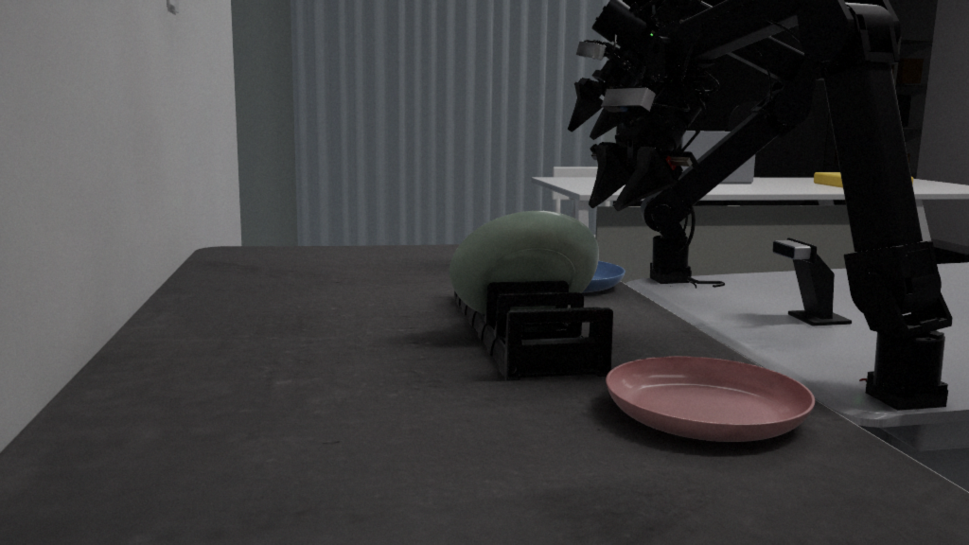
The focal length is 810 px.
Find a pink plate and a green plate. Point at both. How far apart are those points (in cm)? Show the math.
Pink plate: pixel (728, 413), depth ≈ 78.7 cm
Green plate: pixel (554, 245), depth ≈ 98.6 cm
Offset in the image plane ≈ 22.9 cm
Depth offset = 98.6 - 78.7 = 19.9 cm
Distance = √(offset in the image plane² + depth offset²) = √(22.9² + 19.9²) = 30.3 cm
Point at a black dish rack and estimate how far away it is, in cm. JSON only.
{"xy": [522, 346], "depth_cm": 89.1}
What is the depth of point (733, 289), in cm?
134.3
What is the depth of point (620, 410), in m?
0.80
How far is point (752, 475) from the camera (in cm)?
66.2
